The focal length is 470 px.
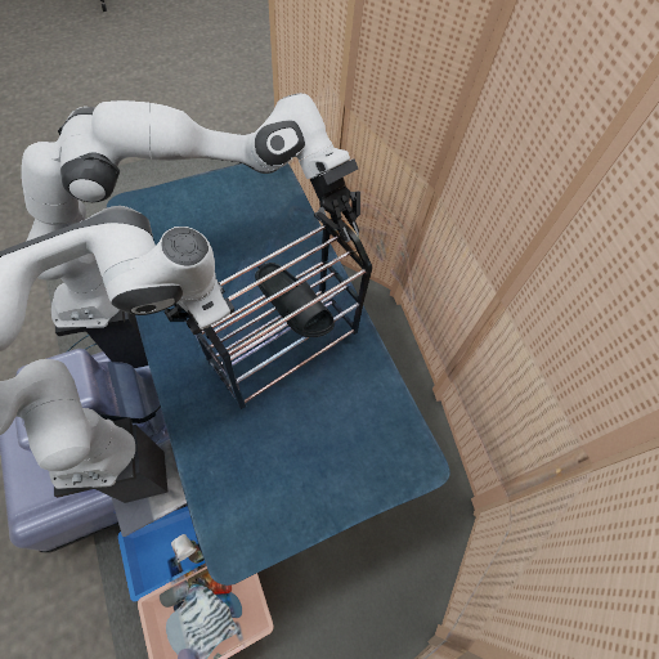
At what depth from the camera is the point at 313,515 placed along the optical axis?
127.6cm

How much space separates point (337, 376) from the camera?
1.473m

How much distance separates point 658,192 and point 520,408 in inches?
31.18

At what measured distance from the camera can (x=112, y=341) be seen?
162.5 cm

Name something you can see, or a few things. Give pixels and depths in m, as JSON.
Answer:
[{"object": "shoe rack", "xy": [234, 388], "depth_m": 1.225}]

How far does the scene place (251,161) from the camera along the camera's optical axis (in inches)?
44.33

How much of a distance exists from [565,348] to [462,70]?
33.50 inches

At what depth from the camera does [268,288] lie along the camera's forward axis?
131.9cm

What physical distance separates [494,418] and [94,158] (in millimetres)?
1437

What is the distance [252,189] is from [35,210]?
87.2 centimetres

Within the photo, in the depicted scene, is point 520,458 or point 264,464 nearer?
point 264,464

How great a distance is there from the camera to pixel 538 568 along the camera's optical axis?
120.6cm

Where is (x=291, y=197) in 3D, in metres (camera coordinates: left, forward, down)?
(0.146, 1.816, -0.506)

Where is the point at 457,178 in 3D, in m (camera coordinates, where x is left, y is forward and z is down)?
(-0.432, 1.598, -0.511)

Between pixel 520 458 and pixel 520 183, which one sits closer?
pixel 520 183

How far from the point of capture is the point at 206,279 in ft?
2.619

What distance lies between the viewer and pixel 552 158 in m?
1.135

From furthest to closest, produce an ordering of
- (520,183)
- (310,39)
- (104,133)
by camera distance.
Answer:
(310,39) → (520,183) → (104,133)
